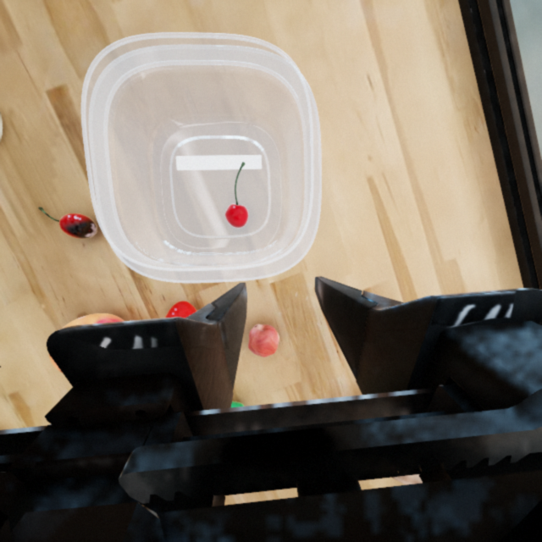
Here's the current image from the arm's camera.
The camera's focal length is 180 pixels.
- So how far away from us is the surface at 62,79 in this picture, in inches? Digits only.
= 6.6
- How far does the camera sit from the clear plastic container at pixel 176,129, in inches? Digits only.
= 6.9
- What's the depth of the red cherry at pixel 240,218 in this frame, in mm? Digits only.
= 165
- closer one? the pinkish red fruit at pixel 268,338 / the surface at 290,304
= pinkish red fruit at pixel 268,338
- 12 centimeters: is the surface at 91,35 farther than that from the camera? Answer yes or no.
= yes
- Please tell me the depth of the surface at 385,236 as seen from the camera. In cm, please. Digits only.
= 19.6
